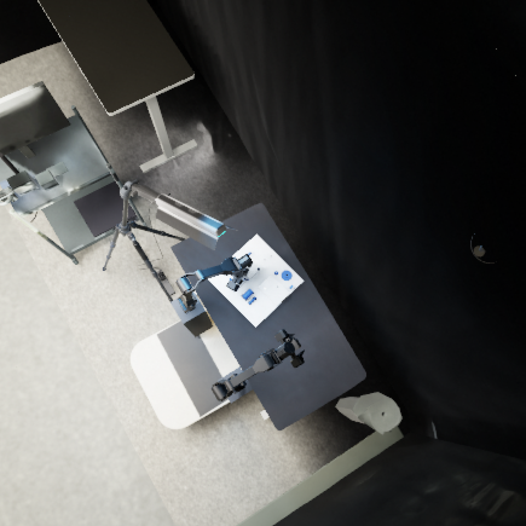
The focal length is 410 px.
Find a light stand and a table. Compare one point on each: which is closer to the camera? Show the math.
Light stand: pixel (186, 218), depth ≈ 156.6 cm
Table: pixel (121, 68), depth ≈ 254.1 cm
Comparison: 156.6 < 254.1
Closer to the camera: light stand
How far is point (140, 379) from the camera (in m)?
2.71
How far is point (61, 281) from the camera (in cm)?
307.4
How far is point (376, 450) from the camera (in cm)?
304.9
